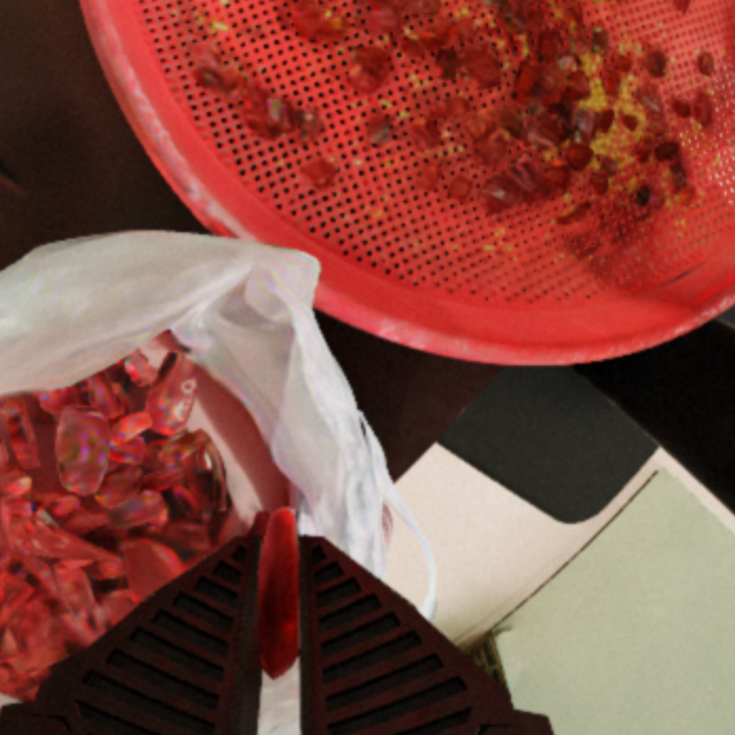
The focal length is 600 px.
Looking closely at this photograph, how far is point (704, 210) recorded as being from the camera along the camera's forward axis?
0.343 meters

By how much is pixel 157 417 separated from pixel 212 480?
0.047 m

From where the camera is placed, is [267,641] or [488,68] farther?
[488,68]

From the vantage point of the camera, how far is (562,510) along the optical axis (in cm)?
97.1

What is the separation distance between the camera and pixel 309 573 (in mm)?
91

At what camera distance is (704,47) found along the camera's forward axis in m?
0.304

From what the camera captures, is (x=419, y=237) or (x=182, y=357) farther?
(x=419, y=237)

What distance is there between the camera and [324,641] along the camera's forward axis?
3.06 inches

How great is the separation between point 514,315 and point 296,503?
0.154 metres

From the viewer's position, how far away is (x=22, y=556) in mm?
260

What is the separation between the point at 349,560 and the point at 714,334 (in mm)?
622

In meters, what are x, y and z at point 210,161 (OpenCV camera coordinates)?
(-0.076, -0.098, 0.269)

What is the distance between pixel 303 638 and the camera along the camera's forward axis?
78mm

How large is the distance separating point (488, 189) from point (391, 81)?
0.080 m

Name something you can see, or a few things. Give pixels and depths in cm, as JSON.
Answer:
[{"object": "red chili pepper", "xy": [53, 541], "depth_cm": 24.3}, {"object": "red perforated tray", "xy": [165, 100], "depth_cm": 25.1}]

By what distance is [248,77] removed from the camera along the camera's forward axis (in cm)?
28.7

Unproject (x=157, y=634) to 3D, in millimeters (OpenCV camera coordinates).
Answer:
(-27, 39, 75)

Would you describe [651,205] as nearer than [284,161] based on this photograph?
No
